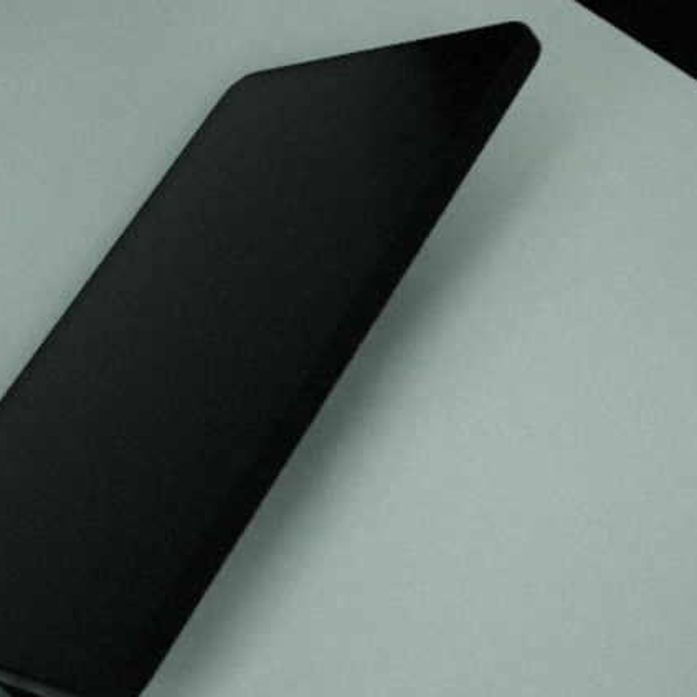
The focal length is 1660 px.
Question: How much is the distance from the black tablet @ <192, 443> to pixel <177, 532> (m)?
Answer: 0.032

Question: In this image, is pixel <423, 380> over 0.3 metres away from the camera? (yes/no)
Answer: Yes

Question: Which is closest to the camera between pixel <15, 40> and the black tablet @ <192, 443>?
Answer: black tablet @ <192, 443>

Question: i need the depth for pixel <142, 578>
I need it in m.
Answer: 0.413

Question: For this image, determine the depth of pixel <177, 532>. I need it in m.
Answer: 0.417

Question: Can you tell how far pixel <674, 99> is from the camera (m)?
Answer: 0.610

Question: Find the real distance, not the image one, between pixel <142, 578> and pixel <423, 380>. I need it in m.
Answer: 0.169

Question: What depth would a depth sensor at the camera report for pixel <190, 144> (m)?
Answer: 0.579

